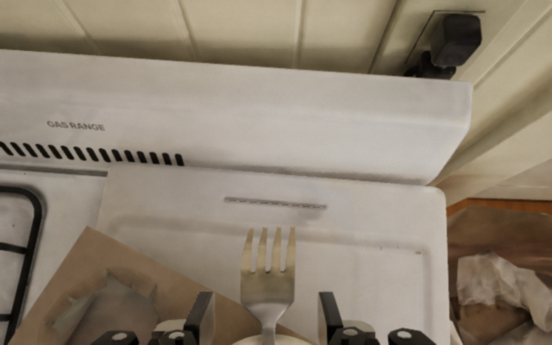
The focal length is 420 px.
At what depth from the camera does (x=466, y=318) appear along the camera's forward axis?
1.725 ft

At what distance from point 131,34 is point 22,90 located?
8.9 centimetres

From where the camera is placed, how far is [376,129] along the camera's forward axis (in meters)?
0.315

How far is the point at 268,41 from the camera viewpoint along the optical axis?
0.328 m

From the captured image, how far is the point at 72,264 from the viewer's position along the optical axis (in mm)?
261

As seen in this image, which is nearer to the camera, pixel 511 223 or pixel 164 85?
pixel 164 85

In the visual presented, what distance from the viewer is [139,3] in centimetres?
28.8

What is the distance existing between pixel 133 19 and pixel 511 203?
1341 millimetres

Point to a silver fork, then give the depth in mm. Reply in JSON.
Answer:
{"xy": [259, 287], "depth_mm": 207}

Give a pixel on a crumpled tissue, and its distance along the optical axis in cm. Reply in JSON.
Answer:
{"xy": [492, 277], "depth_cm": 55.6}

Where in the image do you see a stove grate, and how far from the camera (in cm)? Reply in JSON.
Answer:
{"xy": [38, 214], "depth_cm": 38.6}

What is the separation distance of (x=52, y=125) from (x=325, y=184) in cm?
22.6

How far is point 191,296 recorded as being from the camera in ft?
0.843

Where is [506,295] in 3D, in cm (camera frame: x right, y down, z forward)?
(29.9, 15.9, 54.6)

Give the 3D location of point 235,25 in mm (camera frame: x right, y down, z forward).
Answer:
(-29, -108, 308)

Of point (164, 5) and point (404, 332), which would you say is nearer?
point (404, 332)

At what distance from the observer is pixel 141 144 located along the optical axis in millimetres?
350

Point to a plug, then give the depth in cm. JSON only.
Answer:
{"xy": [466, 36], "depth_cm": 26.8}

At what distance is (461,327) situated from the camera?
1.697ft

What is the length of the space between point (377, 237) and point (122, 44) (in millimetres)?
258

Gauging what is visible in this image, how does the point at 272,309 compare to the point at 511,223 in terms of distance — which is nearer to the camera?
the point at 272,309
